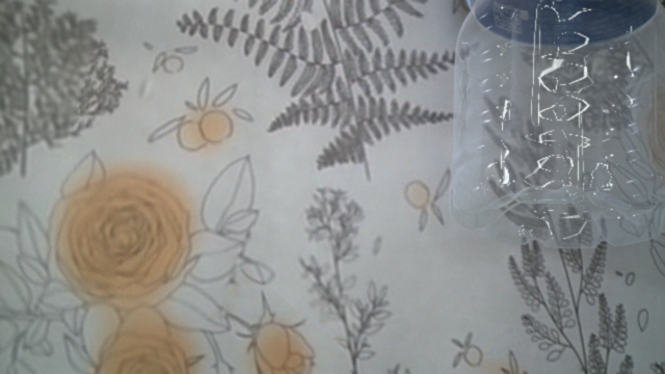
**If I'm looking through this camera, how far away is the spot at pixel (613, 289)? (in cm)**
roughly 24.6 cm

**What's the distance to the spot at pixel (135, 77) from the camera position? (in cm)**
roughly 24.1 cm

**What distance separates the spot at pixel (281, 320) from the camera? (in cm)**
roughly 22.7 cm

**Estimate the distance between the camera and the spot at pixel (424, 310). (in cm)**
roughly 23.5 cm

